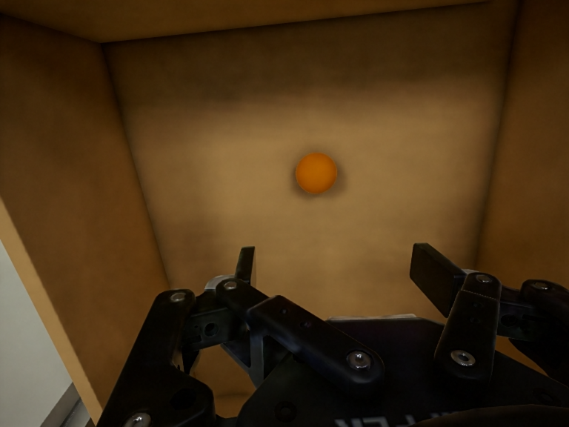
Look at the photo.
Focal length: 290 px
Is the pointing axis of your fingers within 1.4 centimetres of the orange ball? (Y/N) Answer: N
If the gripper moves 7.9 centimetres in the direction it points, is it still short of the orange ball, or not? (Y/N) Answer: Y
What depth would a depth sensor at the camera report for pixel (510, 4)? A rough figure will do. Spell it out. Answer: twenty-five centimetres
Does the end effector have to travel left to line up with pixel (96, 254)? (Y/N) Answer: Y
Self-check: in my camera frame, up or down to aim at pixel (96, 254)? Answer: down
